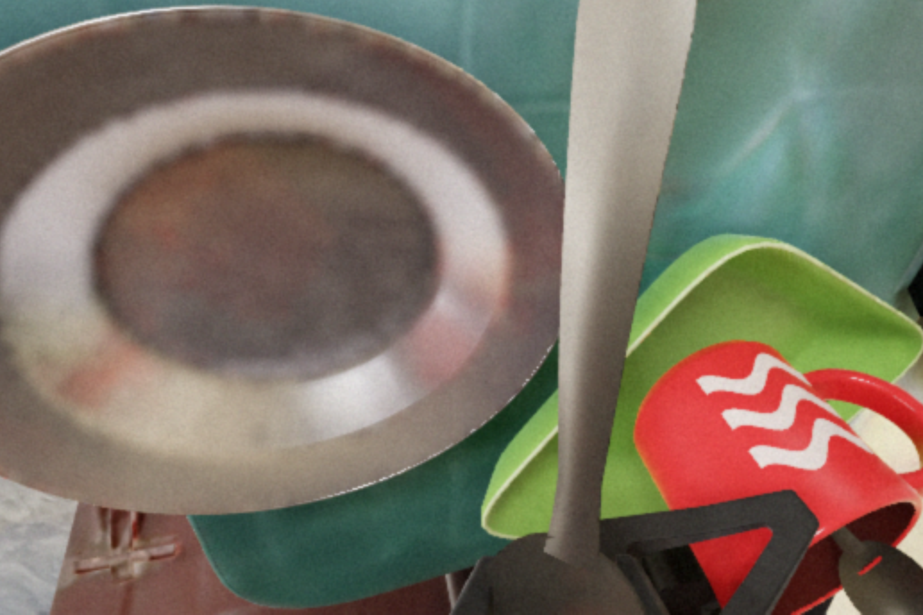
Prompt: Is 0.2 m more than the distance from the fingertips to the red mug located at column 746, row 410?
Response: Yep

